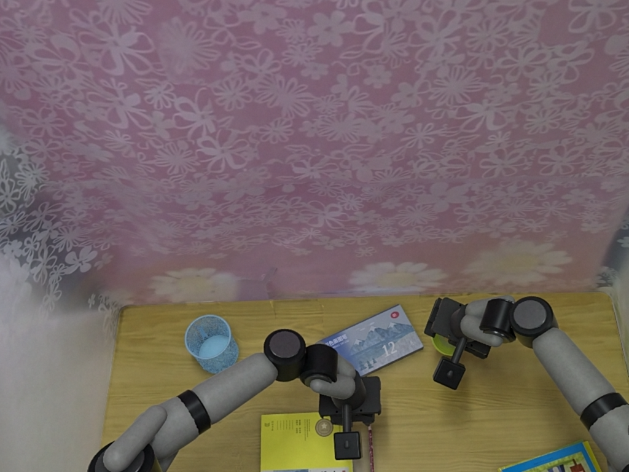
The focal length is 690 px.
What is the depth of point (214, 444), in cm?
132.6
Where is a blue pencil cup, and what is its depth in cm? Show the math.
Location: (220, 347)
Edge pixels: (190, 353), (231, 333)
Size in pixels = √((231 − 190)² + (353 − 333)²) = 46 px
Real size ≈ 8.5 cm
Depth = focal length × real size / size in pixels = 690 × 8.5 / 46 = 127.5 cm
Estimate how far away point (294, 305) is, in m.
1.45
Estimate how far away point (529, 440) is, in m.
1.28
